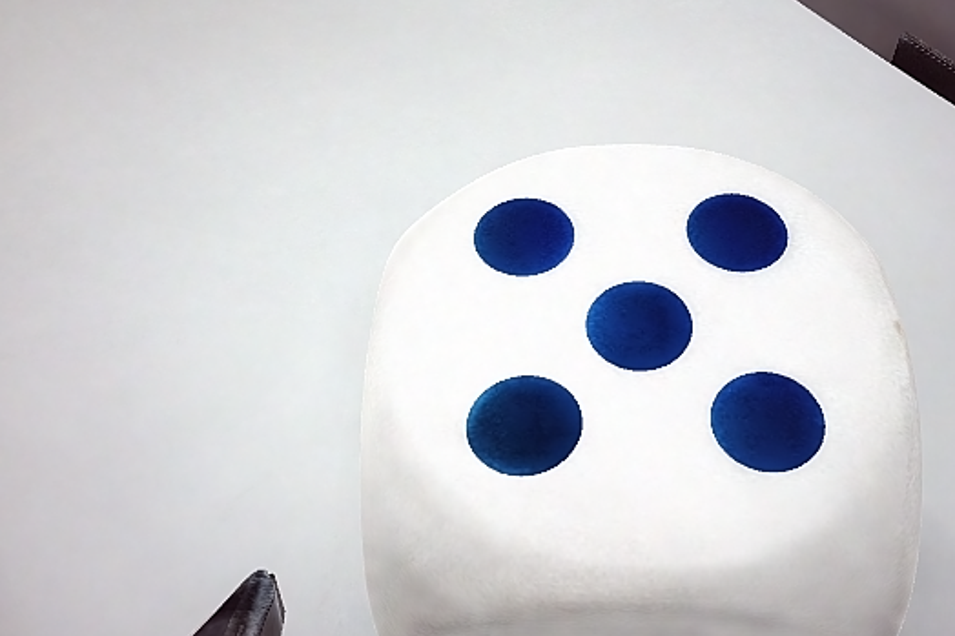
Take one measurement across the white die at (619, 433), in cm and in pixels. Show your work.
Real size ≈ 7.8 cm
Opposite edges: (360, 433), (920, 433)
Size in pixels = 920 - 360 = 560 px
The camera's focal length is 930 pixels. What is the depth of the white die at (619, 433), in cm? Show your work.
Depth = focal length · real size / size in pixels = 930 · 7.8 / 560 = 13.0 cm
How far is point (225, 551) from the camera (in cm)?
20.5
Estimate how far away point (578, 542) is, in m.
0.12
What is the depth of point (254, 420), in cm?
22.2
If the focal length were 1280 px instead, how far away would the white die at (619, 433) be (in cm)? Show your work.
Depth = focal length · real size / size in pixels = 1280 · 7.8 / 560 = 17.8 cm
